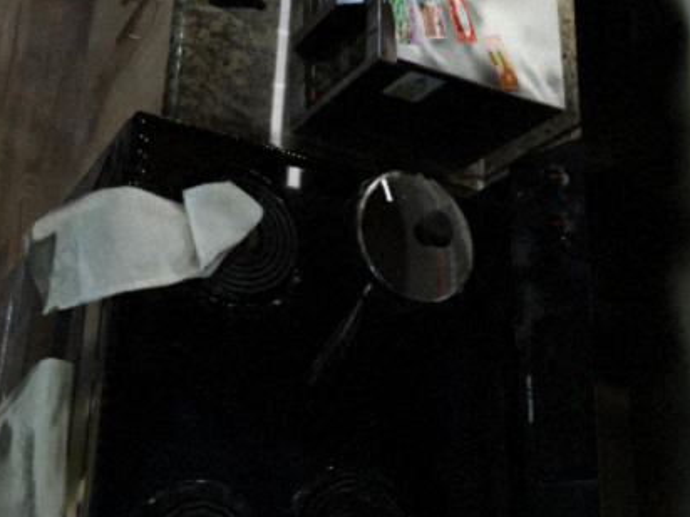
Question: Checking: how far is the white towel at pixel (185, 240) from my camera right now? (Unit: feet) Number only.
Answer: 4.5

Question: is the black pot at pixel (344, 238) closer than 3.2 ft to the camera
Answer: no

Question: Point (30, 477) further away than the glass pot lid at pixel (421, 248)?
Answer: no

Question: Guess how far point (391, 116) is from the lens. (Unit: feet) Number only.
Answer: 5.0

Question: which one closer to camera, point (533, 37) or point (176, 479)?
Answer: point (176, 479)

